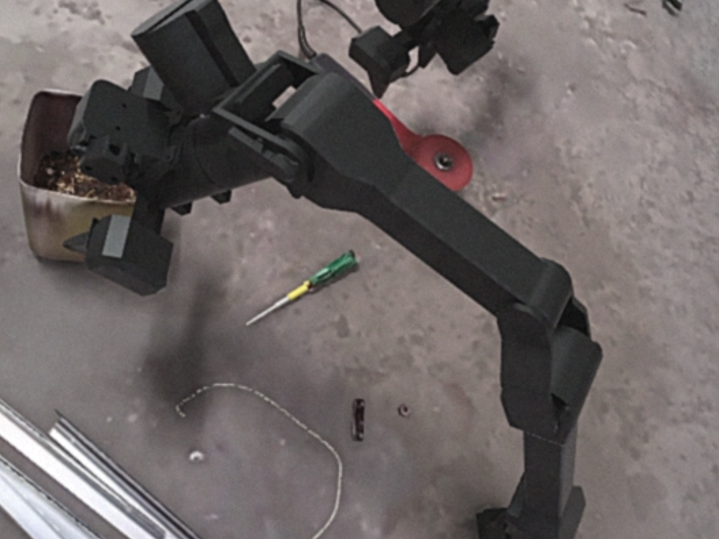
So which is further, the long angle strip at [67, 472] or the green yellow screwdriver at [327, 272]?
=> The green yellow screwdriver
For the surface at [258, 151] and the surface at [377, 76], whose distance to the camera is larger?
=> The surface at [377, 76]
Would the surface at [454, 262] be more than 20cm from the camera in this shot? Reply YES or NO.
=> YES
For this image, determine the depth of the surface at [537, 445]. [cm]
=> 54.5cm
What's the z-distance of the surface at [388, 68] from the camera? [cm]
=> 72.0cm
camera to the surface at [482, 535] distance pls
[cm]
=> 76.7cm
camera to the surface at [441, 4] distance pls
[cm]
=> 71.0cm
